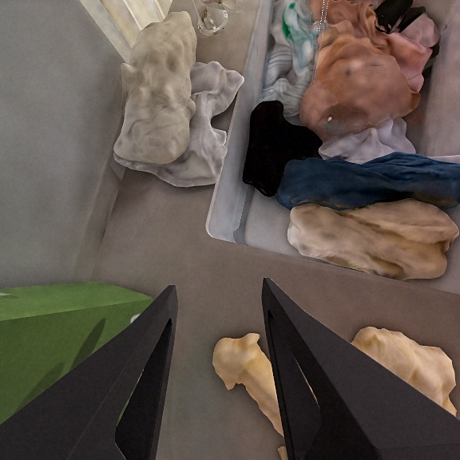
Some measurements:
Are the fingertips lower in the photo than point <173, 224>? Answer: Yes.
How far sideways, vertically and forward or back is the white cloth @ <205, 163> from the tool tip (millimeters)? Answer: left: 17, up: 9, forward: 213
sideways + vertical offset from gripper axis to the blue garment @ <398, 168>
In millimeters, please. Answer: right: 213, up: 10
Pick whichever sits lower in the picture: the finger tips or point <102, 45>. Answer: The finger tips.
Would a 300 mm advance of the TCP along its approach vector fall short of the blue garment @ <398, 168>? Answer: No.
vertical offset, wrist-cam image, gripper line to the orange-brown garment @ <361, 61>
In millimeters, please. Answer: up: 132
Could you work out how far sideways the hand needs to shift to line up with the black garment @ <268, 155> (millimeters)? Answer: right: 87
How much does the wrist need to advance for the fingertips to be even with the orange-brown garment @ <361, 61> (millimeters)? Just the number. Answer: 358
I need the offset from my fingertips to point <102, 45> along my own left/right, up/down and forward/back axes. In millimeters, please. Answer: left: 136, up: 136, forward: 274
